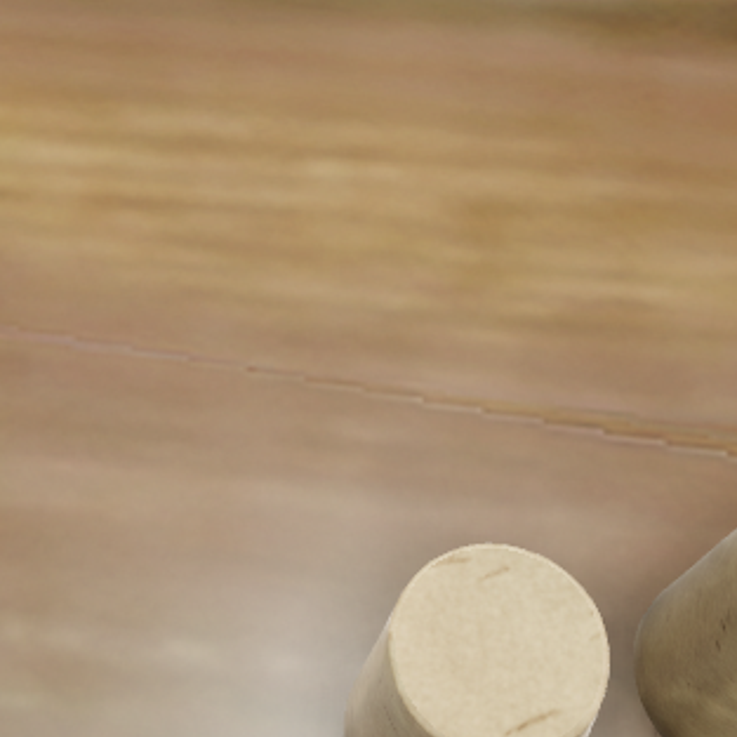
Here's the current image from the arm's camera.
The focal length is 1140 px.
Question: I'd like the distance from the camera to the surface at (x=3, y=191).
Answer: 138 millimetres

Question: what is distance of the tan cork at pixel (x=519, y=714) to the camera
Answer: 79 millimetres

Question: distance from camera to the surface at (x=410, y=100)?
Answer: 146 millimetres

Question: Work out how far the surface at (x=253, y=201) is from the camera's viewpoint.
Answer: 138 millimetres

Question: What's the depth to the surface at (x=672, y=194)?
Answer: 140 millimetres

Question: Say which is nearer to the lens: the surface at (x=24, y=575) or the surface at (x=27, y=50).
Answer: the surface at (x=24, y=575)

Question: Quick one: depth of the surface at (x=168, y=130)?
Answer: 143 millimetres

